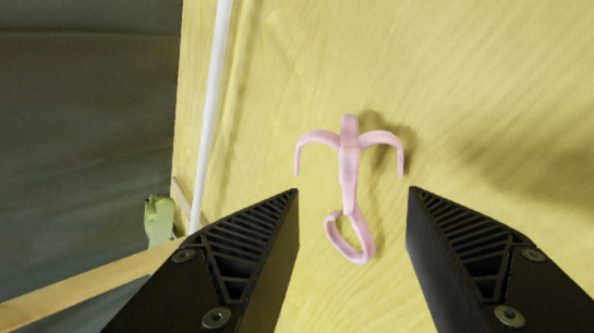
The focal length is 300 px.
how far away is the pink hook near x=349, y=137 from the camera in this shot
Use mm. Leave out the unit. 177
How far is pixel x=545, y=155 from me, looking through this camera in mm? Leave out the unit. 123
Please tell me the depth of pixel x=404, y=267 as seen from the camera. Use mm. Leave out the unit. 206
How much farther than pixel x=532, y=291 is pixel x=541, y=242 from the camera in mm? Leave out the unit. 75
Pixel x=498, y=197 is further than pixel x=240, y=247 by how much in mm? Leave out the unit. 58
How much distance separates the camera from pixel x=360, y=304 in mm? Leave out the unit. 253
What's the distance between pixel x=240, y=247 and pixel x=360, y=304 in mm? Leave out the unit. 202
In the actual world, pixel x=545, y=155 is how far from the pink hook near x=349, y=137 in mm? Leave out the unit. 99
